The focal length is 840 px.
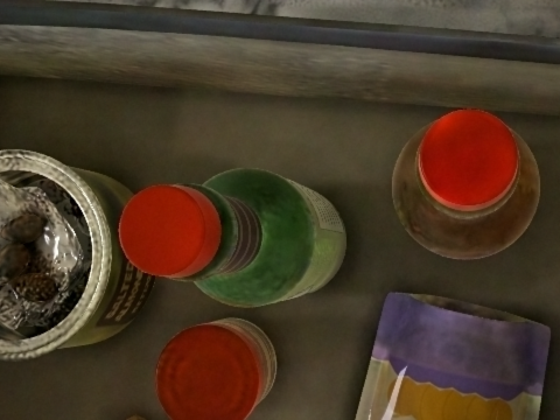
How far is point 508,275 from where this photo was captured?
1.194ft

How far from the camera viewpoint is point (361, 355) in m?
0.375

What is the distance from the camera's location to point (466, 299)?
1.204 feet

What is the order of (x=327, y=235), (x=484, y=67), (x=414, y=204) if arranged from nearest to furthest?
(x=414, y=204) → (x=484, y=67) → (x=327, y=235)

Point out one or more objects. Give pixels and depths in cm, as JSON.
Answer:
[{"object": "almond", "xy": [9, 256], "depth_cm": 36.5}]

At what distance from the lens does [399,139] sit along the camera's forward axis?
0.377 metres

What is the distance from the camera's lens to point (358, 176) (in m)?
0.380

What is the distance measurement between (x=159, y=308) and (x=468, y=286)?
14.3cm

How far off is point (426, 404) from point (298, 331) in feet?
0.229

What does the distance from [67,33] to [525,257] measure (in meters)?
0.212

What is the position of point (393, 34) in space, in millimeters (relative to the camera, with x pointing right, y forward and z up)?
(36, 266, 56)

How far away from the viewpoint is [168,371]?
339mm

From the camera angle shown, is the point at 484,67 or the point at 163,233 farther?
the point at 484,67

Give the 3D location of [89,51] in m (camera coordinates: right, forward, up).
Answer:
(-0.079, 0.350, 0.065)

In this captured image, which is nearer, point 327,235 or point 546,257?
point 327,235

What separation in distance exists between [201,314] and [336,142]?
3.99 inches

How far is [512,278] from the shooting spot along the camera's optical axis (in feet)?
1.192

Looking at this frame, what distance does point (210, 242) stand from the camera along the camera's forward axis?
0.215m
